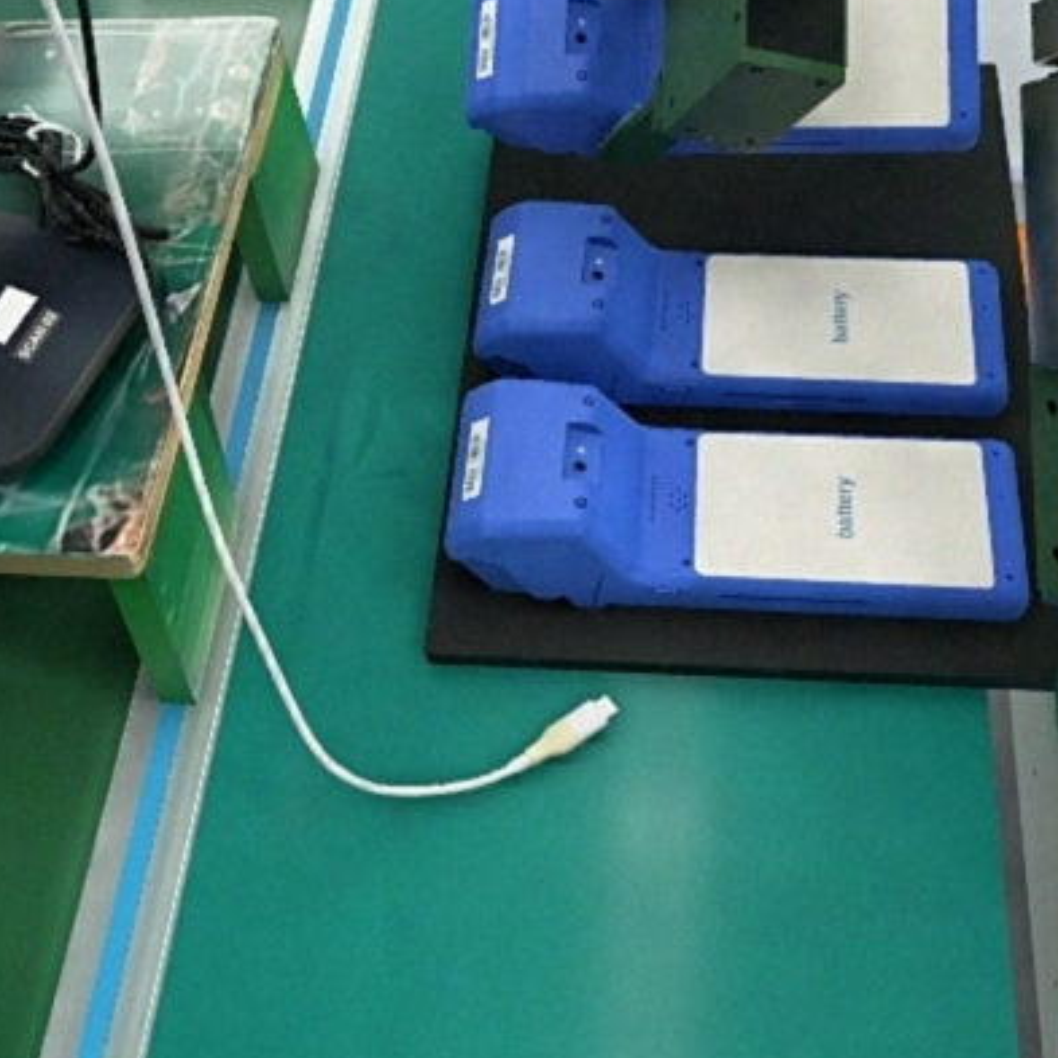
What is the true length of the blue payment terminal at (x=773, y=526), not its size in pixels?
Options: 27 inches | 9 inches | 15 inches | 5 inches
9 inches
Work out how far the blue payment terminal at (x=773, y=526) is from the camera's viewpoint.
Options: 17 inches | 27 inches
27 inches
